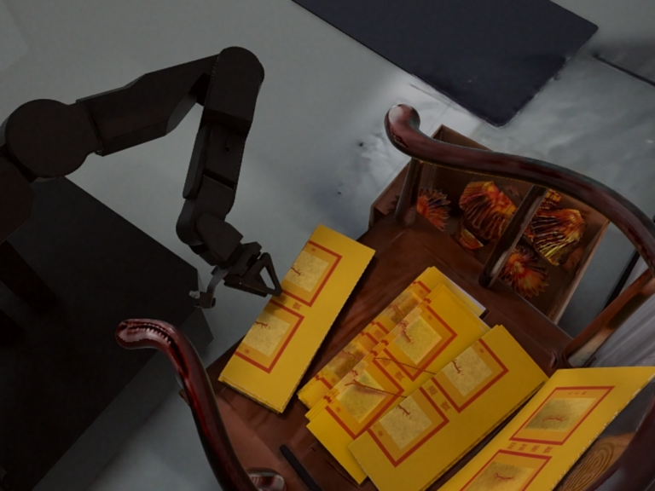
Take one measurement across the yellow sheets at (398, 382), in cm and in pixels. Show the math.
Actual size ~ 34.4 cm
Endpoints: (330, 451), (471, 310)
Size in the image = sqrt((471 - 330)**2 + (451 - 310)**2) = 199 px
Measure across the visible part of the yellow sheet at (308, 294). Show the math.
Actual size ~ 33.4 cm
Endpoints: (250, 391), (344, 235)
Size in the image = sqrt((344 - 250)**2 + (391 - 235)**2) = 182 px
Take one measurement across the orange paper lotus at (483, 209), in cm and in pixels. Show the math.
Actual size ~ 15.8 cm
Endpoints: (462, 245), (497, 187)
Size in the image = sqrt((497 - 462)**2 + (245 - 187)**2) = 68 px
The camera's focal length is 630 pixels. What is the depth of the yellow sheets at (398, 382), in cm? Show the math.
Depth = focal length * actual size / size in the image = 630 * 34.4 / 199 = 108.9 cm
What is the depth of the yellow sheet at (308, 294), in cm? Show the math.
Depth = focal length * actual size / size in the image = 630 * 33.4 / 182 = 115.6 cm
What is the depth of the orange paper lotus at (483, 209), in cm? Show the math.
Depth = focal length * actual size / size in the image = 630 * 15.8 / 68 = 146.4 cm
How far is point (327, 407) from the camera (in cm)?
100.3
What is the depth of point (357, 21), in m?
2.127
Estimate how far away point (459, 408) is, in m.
1.020
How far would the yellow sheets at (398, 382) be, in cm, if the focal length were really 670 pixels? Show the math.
Depth = focal length * actual size / size in the image = 670 * 34.4 / 199 = 115.8 cm
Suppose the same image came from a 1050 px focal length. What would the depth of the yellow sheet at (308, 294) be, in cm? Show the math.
Depth = focal length * actual size / size in the image = 1050 * 33.4 / 182 = 192.7 cm
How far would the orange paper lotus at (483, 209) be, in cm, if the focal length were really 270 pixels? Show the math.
Depth = focal length * actual size / size in the image = 270 * 15.8 / 68 = 62.7 cm
